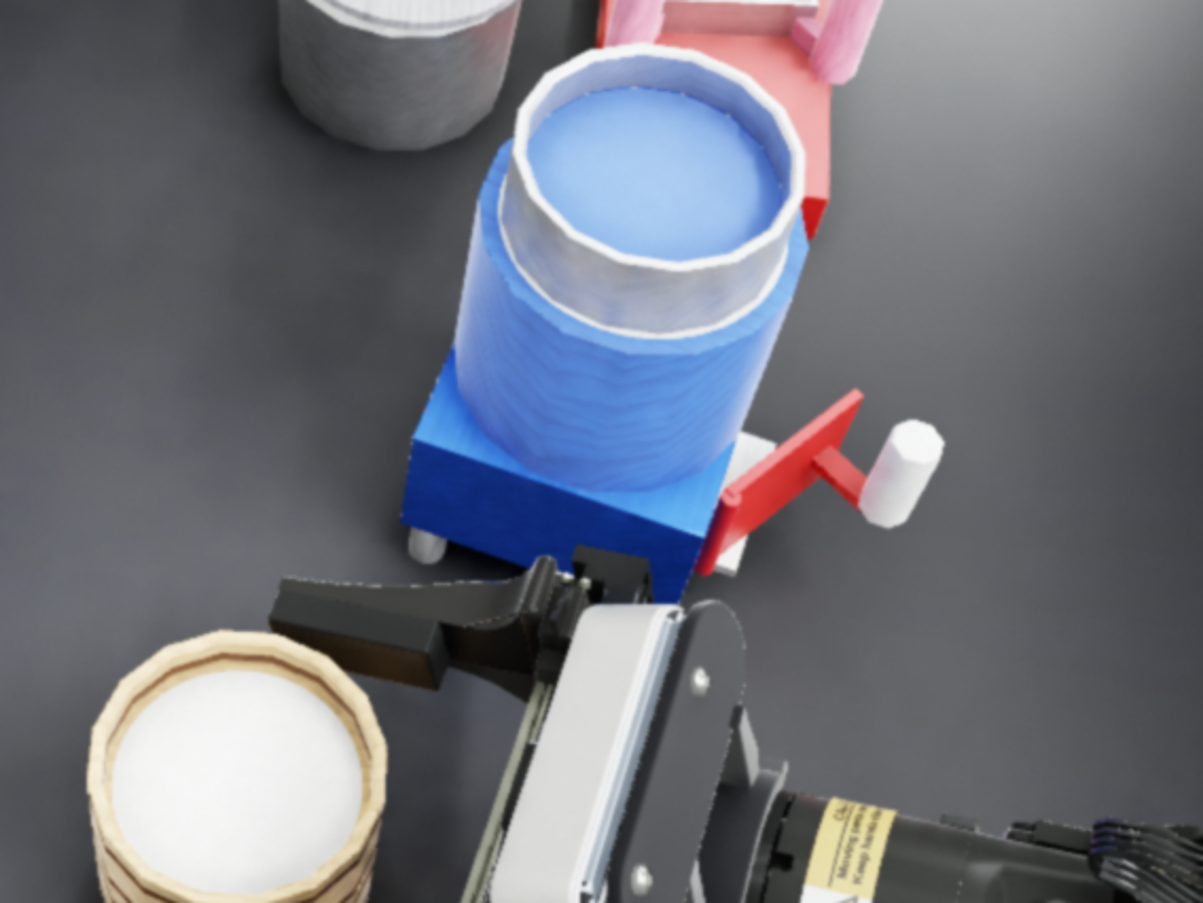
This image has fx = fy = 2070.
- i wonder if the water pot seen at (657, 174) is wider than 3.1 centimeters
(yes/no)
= yes
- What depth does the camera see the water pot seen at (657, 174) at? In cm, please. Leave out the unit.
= 52.2
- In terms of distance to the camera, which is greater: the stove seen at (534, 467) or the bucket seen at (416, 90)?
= bucket
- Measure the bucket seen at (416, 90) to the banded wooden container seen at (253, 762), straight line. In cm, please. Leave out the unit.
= 26.2
